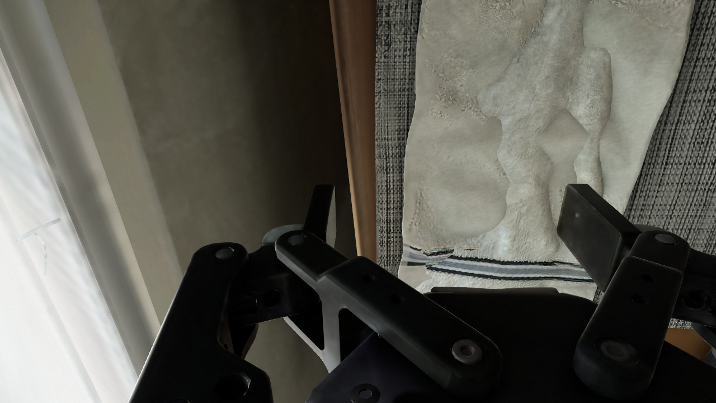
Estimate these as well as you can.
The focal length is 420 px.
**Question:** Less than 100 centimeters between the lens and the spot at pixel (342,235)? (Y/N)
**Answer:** Y

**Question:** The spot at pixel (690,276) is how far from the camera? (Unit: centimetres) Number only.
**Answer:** 11.0

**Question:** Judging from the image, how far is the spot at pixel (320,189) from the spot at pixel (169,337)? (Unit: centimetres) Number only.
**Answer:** 7.8

